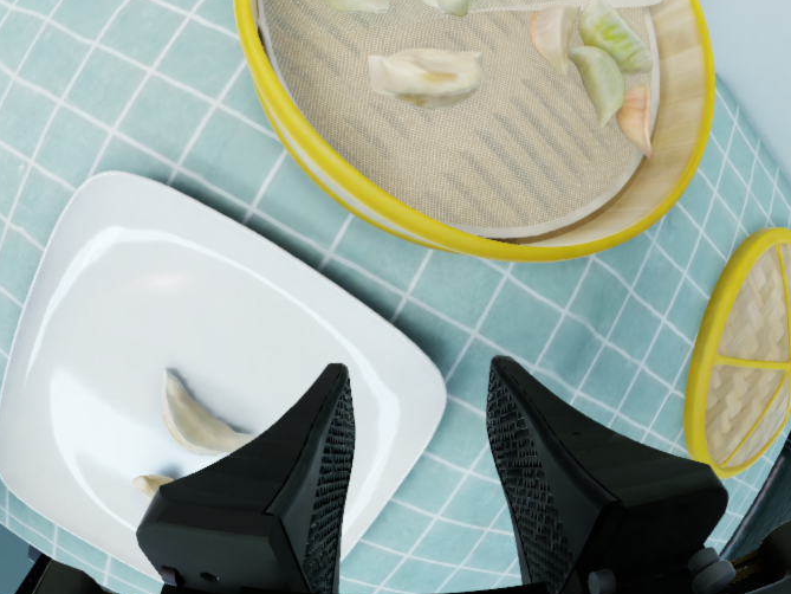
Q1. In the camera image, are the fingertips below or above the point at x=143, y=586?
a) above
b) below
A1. a

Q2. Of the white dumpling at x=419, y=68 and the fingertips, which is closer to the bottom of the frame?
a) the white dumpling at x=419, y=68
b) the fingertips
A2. b

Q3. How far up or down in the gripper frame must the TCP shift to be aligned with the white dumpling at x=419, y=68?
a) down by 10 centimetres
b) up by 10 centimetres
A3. b

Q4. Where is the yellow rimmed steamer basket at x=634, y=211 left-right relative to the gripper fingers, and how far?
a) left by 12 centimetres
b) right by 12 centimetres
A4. b

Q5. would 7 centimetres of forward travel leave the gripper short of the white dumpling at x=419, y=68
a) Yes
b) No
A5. a

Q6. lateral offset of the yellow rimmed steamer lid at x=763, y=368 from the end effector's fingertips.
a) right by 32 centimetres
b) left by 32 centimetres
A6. a

